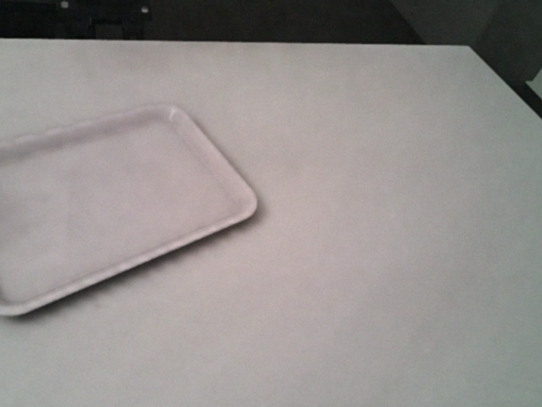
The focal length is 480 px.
What distance is the white tray at (75, 209) from the camera at, in centimeters? Digits only.
Answer:
43.7
How far away from the viewer does pixel (70, 113) sit, in centimeters? Digits only.
Answer:
52.7
Given 31 cm, is pixel (228, 240) nearer the camera than that?
Answer:
no
Could you estimate how far pixel (304, 323) is from the camera, in centimeters? Digits only.
Answer:
41.4
